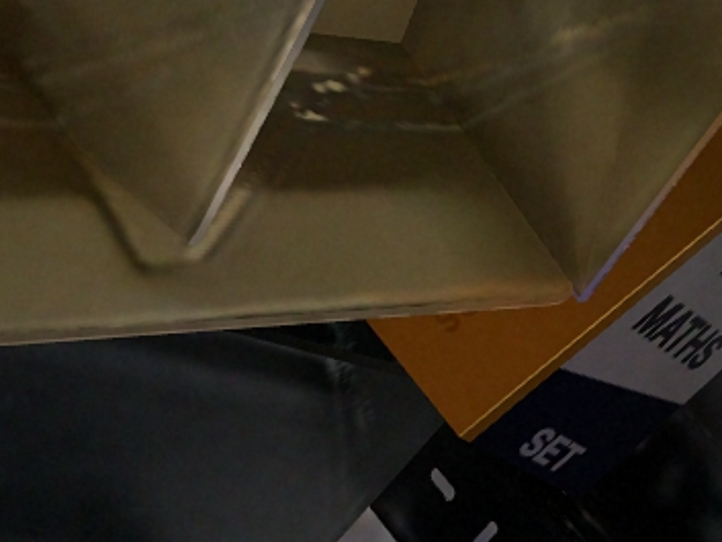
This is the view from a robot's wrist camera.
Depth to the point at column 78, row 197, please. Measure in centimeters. Looks like 26.5 centimeters.
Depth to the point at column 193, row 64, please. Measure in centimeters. Looks like 25.7 centimeters.
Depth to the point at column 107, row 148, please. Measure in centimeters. Looks like 27.2 centimeters.
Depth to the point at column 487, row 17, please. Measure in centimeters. Looks like 33.1 centimeters.
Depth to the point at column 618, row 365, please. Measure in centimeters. Looks like 40.3 centimeters.
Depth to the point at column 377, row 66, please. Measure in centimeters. Looks like 34.8 centimeters.
